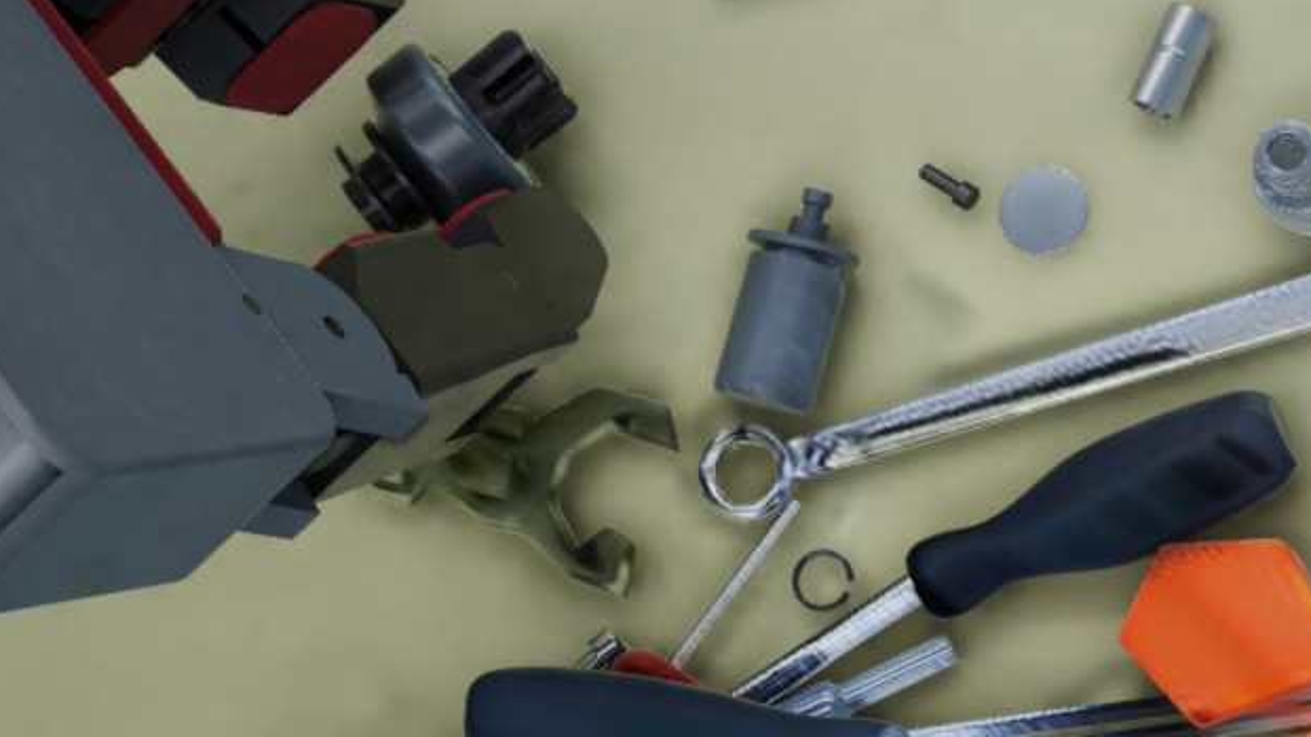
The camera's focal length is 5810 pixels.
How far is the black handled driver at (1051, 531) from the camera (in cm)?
131.0
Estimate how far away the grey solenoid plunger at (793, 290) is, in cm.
132.3
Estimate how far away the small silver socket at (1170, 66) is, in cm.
135.2
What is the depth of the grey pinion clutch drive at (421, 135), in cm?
133.3
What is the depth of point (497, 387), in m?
1.235
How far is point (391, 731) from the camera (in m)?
1.327
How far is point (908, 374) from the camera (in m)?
1.313
